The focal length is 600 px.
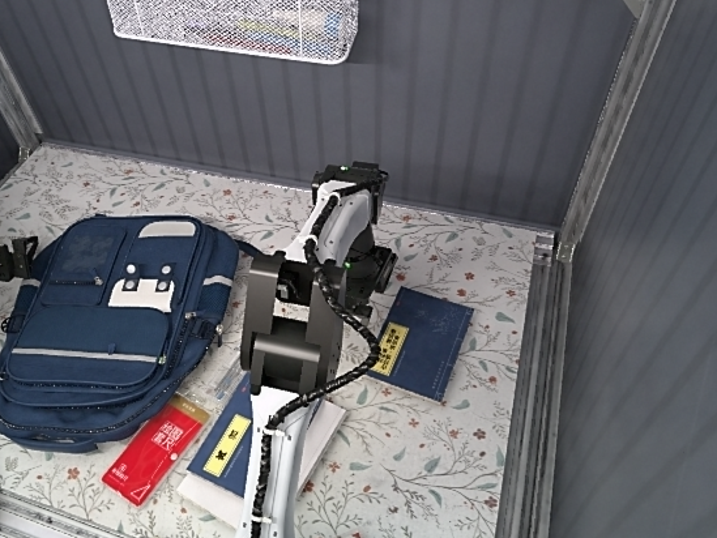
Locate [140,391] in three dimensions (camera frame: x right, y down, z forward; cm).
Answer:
(-32.3, 18.0, 85.8)

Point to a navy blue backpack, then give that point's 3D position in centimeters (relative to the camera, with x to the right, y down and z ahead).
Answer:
(82, 302), at (-46.7, 5.6, 97.5)

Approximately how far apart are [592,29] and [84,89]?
3.177 feet

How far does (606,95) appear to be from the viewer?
0.942 meters

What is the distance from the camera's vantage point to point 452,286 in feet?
3.433

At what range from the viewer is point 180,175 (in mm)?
1249

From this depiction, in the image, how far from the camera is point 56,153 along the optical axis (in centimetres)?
130.8

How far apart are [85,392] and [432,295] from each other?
57.5cm

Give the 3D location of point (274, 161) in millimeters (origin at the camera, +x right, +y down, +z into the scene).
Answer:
(-175, -223, 1233)

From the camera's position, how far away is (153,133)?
4.164ft

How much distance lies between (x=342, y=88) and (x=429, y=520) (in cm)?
70.5

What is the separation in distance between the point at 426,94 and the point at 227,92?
379mm

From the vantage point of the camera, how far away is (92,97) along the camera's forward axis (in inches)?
48.63

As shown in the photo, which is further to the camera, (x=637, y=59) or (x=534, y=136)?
(x=534, y=136)

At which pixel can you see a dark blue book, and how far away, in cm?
(422,325), 98.0 cm

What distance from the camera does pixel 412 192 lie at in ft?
3.927

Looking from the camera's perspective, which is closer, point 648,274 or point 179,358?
point 648,274

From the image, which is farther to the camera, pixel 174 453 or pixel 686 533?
pixel 174 453

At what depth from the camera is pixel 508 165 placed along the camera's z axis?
1.086 m
